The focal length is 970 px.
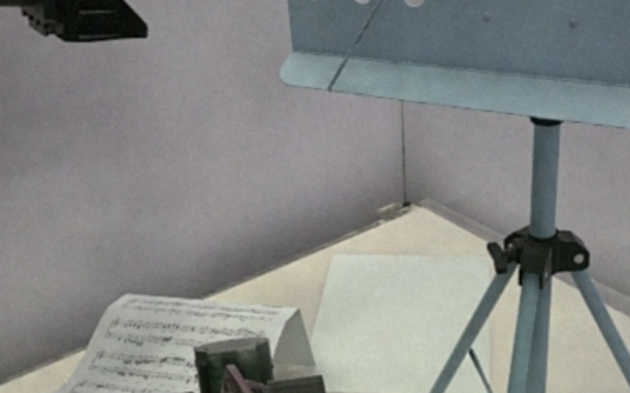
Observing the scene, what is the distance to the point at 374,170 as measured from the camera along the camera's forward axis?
4.779 feet

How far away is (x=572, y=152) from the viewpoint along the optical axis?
1205 mm

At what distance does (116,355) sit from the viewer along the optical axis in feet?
3.329

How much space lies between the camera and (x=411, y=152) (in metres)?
1.476

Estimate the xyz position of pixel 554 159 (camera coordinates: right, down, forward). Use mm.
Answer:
(174, -26, 710)

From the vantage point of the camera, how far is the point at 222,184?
1.297m

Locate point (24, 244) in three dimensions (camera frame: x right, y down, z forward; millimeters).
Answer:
(-346, 58, 1151)

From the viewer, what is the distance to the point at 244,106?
1278 millimetres

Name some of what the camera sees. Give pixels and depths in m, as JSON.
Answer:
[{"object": "light blue music stand", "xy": [530, 44], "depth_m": 0.644}]

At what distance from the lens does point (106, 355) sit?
3.338 feet

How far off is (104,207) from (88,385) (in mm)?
284

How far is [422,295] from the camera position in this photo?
4.030 ft
